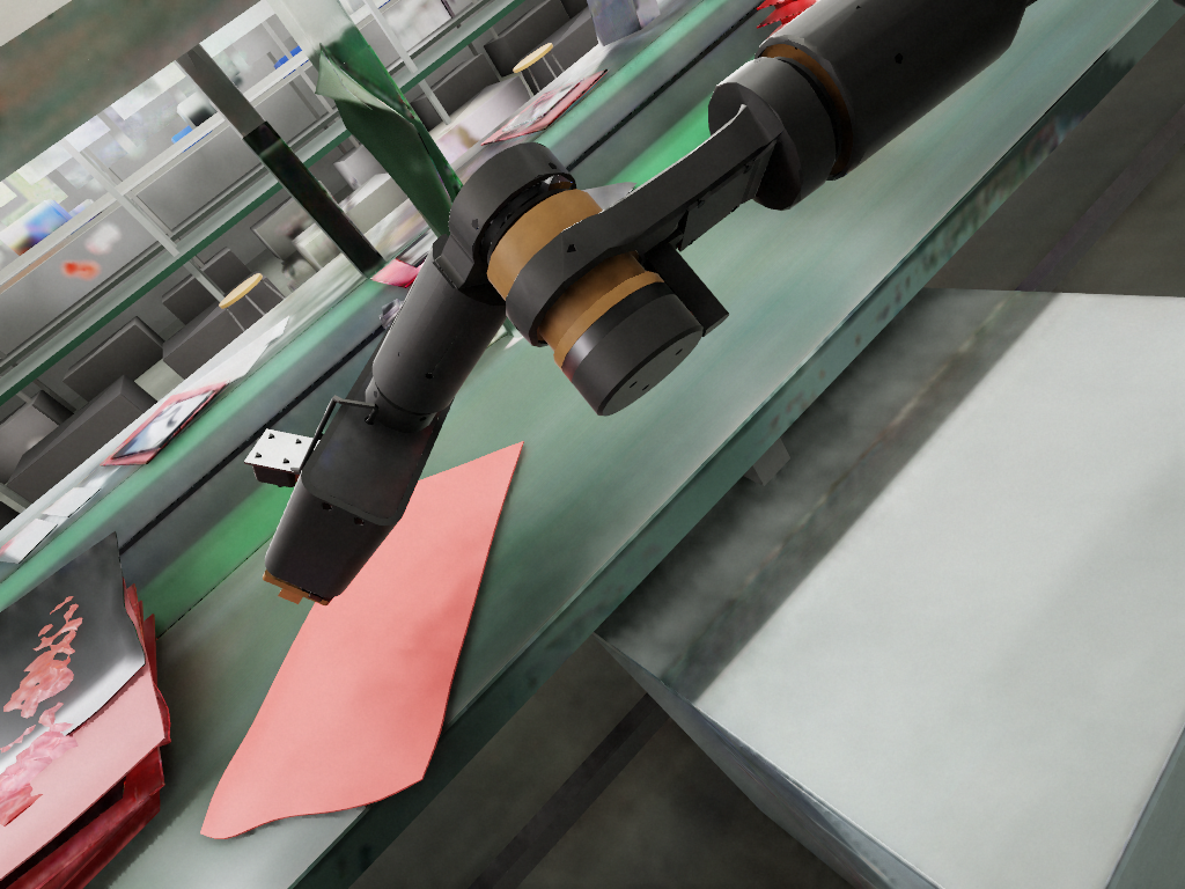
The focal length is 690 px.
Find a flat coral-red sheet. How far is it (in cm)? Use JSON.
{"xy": [394, 622], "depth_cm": 48.8}
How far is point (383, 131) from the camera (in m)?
0.602
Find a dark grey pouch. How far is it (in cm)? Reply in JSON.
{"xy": [98, 587], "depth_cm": 64.2}
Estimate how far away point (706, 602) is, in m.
0.529
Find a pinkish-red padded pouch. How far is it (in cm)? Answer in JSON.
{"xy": [31, 766], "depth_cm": 48.6}
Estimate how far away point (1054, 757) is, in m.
0.350
